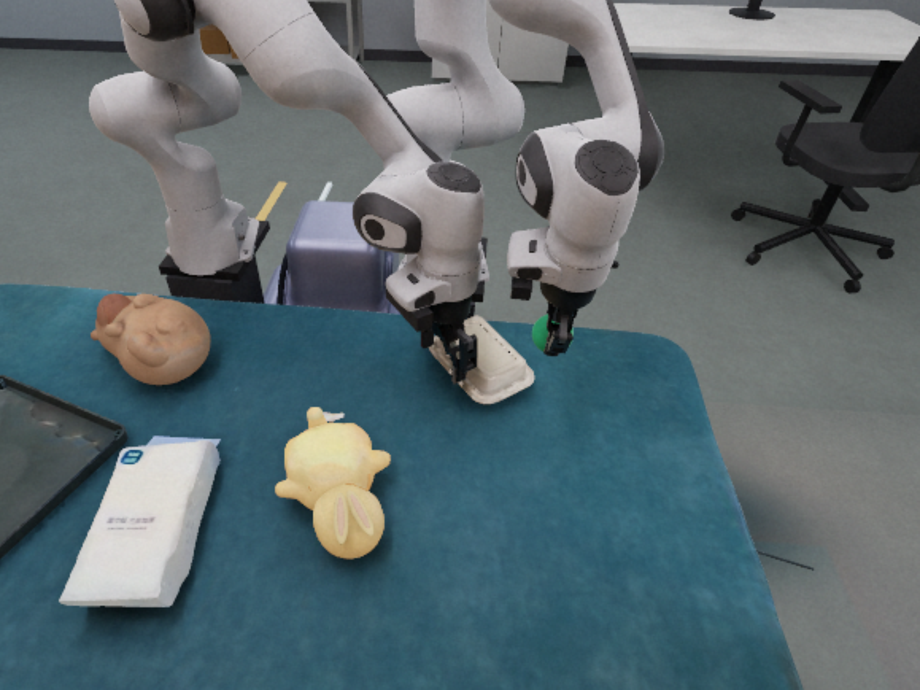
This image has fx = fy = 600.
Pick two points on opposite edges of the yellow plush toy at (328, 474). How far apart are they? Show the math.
Real size ≈ 17.6 cm
Opposite edges: (290, 439), (384, 526)
Apparent size = √((384 - 290)² + (526 - 439)²) = 128 px
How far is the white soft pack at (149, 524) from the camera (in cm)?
74.6
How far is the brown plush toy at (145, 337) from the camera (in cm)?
100.7
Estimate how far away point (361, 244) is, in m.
1.284
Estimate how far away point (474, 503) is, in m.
0.838
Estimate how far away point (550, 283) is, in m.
0.761
